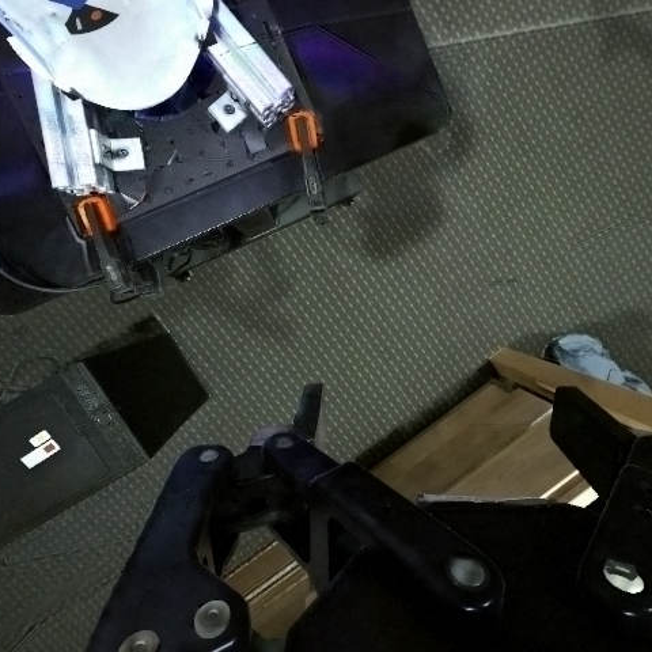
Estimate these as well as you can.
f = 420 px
pointing at the spot at <273, 186>: required horizontal and vertical move
left 133 millimeters; up 83 millimeters
From the tips of the fingers, how far is it to the spot at <204, 182>?
around 420 millimeters
lateral offset of the spot at <193, 16> from the gripper fingers?
left 185 millimeters
Compute the distance along the gripper's forward axis from the finger tips to the spot at <273, 186>.
around 375 millimeters
Homework: given the wrist camera view, must the robot's hand move up or down to point directly at the spot at <193, 16>?
up
